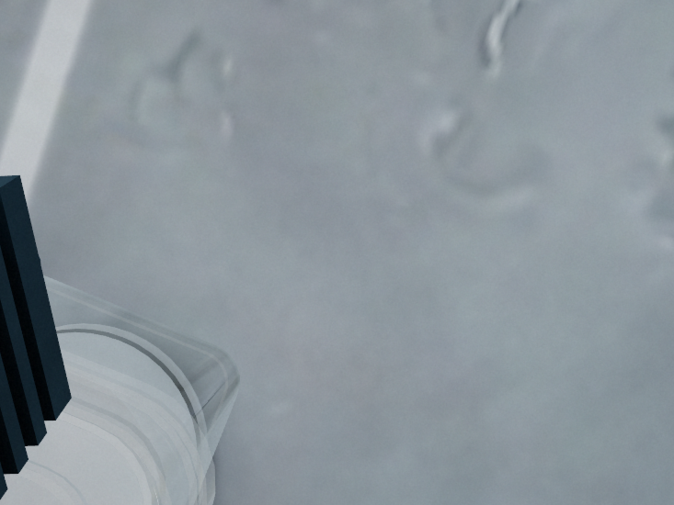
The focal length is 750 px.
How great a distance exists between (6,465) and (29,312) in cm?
1.4

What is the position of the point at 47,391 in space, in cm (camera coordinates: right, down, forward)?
(-2.8, 1.3, 7.4)

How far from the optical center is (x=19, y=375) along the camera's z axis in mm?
69

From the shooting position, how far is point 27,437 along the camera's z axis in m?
0.071

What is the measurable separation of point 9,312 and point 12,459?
0.51 inches

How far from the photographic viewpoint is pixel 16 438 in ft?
0.222

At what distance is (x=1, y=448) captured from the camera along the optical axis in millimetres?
67

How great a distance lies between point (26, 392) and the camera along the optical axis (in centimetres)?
7.0

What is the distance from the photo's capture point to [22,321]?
0.071 meters

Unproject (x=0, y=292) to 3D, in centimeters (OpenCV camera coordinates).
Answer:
(-2.9, 0.3, 6.6)

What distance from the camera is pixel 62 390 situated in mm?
77

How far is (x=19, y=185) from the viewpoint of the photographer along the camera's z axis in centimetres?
7.0

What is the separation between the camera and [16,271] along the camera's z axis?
0.069 m

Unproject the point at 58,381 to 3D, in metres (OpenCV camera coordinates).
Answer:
(-0.028, 0.013, 0.076)
